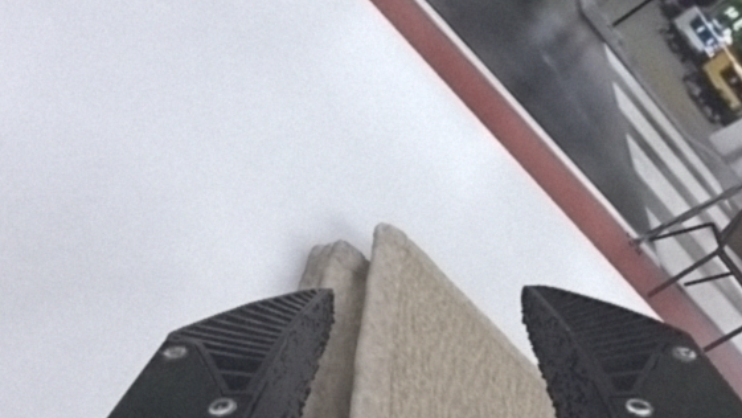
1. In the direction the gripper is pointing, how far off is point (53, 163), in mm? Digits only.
47
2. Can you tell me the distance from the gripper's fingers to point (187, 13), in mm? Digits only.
228
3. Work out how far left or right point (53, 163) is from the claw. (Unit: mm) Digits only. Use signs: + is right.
-138
